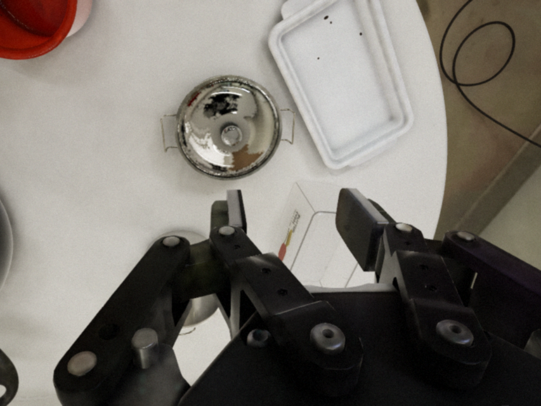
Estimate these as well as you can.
Input: From this photo, how wide is the lid seen at x=208, y=136? Don't use digits.
Output: Ninety-three millimetres
Input: how far apart the white rectangular kitchenware seen at x=368, y=93 and the lid seen at x=208, y=136
Don't use digits.
Output: One hundred seventy-four millimetres
